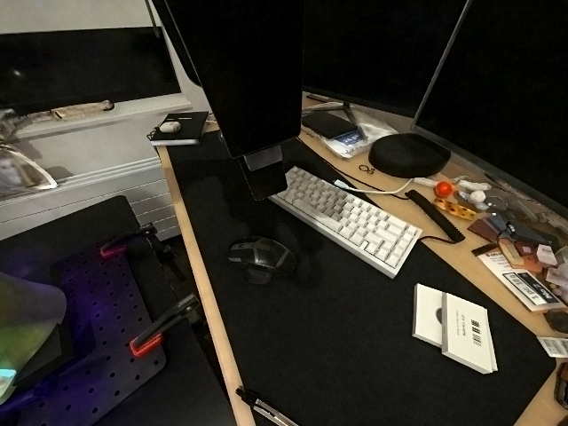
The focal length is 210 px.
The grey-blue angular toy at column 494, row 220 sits 447 mm from the camera.
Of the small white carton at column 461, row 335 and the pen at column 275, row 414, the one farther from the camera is the small white carton.
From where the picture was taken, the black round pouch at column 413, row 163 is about 536 mm away.
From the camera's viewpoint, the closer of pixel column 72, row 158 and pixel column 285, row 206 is pixel column 285, row 206.
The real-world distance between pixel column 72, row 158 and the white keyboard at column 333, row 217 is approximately 1048 mm.
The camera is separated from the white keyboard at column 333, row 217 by 431 mm.
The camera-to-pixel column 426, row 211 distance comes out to 475 mm.
